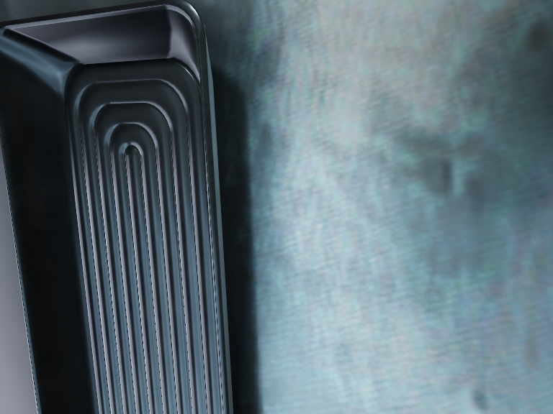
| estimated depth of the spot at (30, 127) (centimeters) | 23.1 |
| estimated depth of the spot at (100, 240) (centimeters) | 23.7 |
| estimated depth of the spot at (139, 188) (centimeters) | 22.1 |
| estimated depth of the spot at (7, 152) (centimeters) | 22.8 |
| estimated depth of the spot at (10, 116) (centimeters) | 22.7 |
